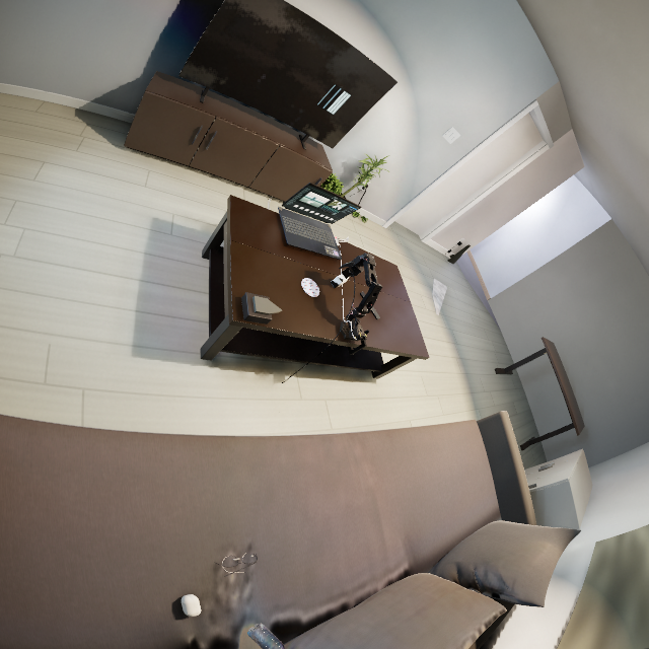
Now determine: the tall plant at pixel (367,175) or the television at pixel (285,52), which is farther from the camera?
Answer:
tall plant
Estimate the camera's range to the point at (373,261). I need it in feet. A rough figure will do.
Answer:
5
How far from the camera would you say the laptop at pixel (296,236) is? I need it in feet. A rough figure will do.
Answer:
5
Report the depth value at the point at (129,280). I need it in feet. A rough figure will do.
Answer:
4
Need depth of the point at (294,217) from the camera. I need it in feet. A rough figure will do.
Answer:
5
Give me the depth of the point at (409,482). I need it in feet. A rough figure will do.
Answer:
4
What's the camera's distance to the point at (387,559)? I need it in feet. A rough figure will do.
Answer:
3
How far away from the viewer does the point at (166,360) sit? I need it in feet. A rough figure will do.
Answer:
4
